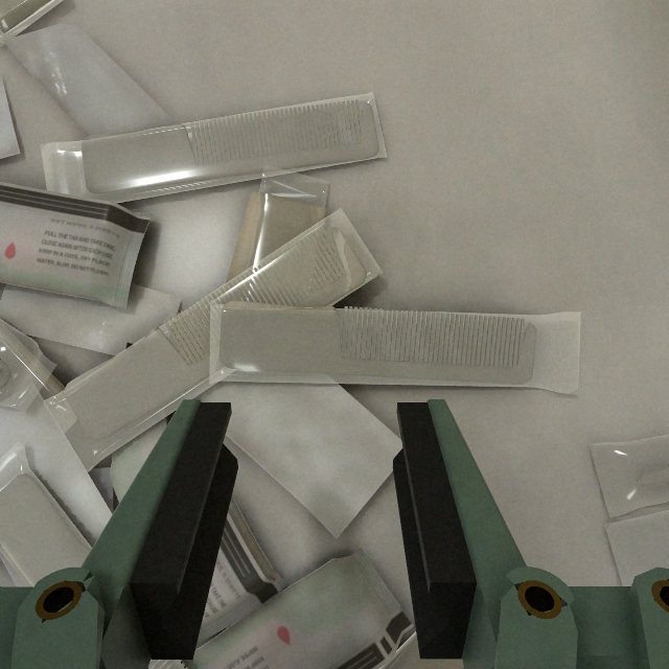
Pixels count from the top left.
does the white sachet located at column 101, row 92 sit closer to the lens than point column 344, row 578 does Nope.
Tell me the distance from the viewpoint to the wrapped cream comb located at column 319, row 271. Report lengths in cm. The camera is 21.8 cm from the wrapped cream comb located at column 319, row 271.
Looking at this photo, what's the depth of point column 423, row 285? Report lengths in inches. About 9.3 in.
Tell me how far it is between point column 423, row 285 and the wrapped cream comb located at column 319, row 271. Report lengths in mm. They're about 51 mm apart.
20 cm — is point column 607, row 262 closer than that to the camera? Nope.
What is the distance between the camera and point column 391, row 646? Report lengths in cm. It's roughly 20.2 cm from the lens.
